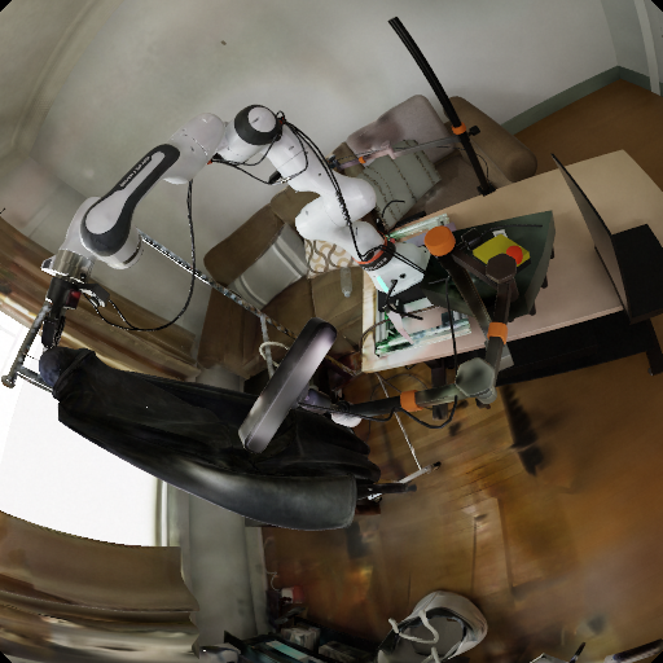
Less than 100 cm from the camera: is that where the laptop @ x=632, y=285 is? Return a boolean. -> true
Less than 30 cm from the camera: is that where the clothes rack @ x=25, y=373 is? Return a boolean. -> false
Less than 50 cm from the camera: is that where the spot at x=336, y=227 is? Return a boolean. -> false
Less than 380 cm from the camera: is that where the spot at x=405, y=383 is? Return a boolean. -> true
